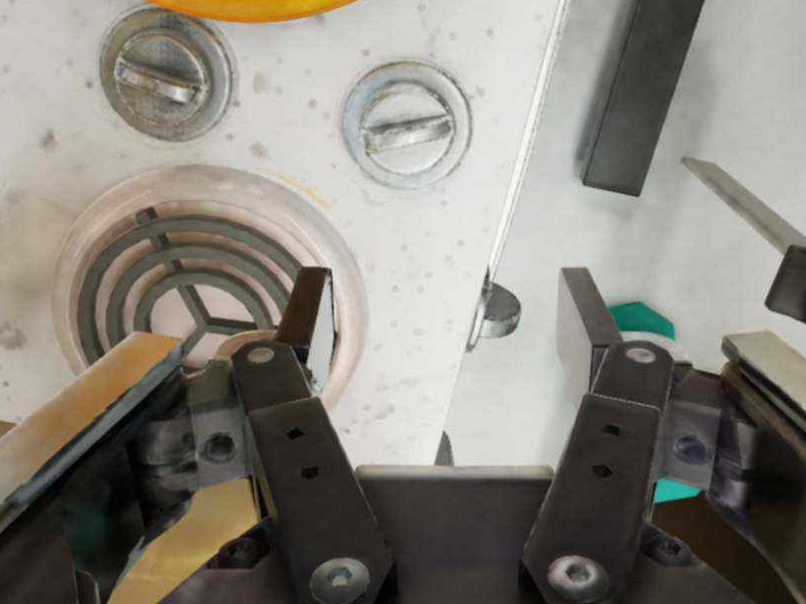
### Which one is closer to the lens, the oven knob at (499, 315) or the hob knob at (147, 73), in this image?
hob knob

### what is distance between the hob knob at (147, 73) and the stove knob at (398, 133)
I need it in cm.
9.4

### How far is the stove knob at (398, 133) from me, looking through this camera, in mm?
296

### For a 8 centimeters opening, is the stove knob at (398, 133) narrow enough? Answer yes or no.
Yes.

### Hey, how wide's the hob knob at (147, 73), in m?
0.037

